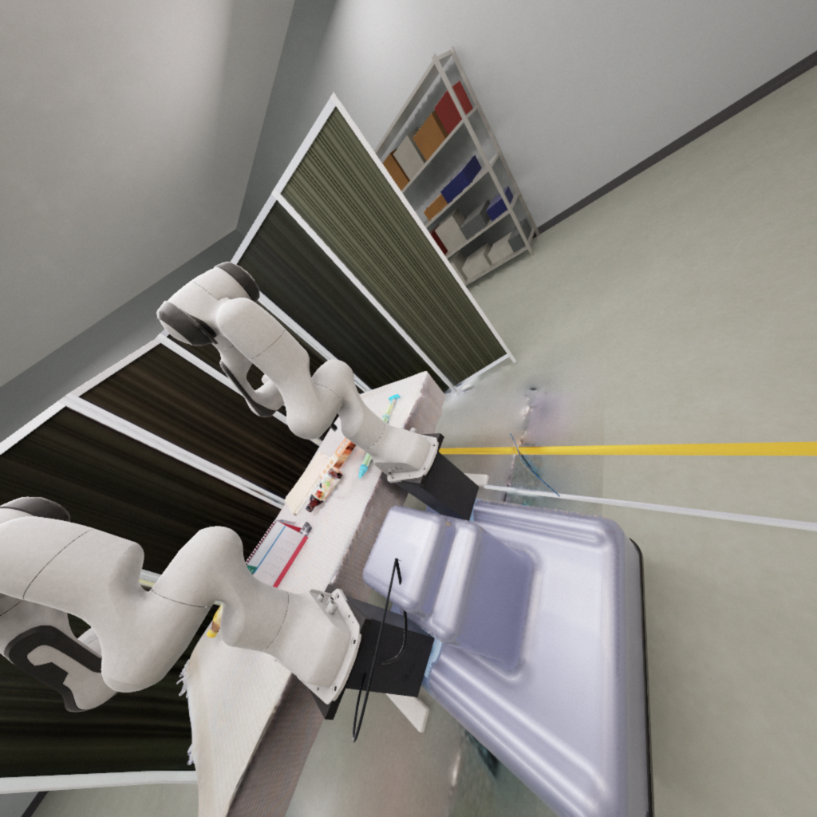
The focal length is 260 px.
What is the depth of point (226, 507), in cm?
154.0
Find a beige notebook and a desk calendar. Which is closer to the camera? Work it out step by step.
Beige notebook: at (297, 491), depth: about 131.2 cm
Desk calendar: at (266, 566), depth: about 93.7 cm
Comparison: 93.7 < 131.2
Closer: desk calendar
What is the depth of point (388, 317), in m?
1.806
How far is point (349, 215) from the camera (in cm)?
145.0
